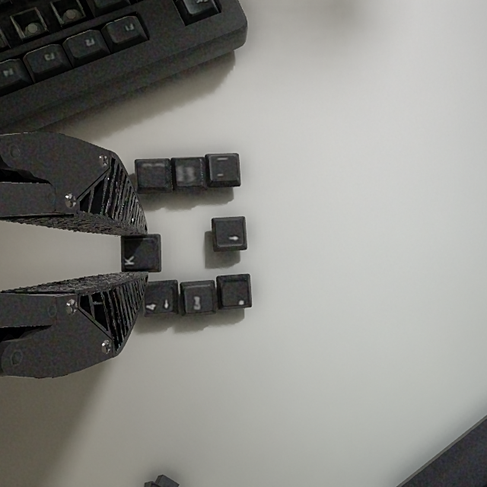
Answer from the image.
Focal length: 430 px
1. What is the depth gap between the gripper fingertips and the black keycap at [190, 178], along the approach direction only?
19 millimetres
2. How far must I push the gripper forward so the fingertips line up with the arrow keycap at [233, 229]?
25 millimetres
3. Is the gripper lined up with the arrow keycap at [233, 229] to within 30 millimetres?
No
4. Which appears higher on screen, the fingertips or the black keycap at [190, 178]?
The black keycap at [190, 178]
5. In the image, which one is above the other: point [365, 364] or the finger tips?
The finger tips
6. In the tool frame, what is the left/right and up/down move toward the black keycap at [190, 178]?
19 millimetres to the right / 38 millimetres up
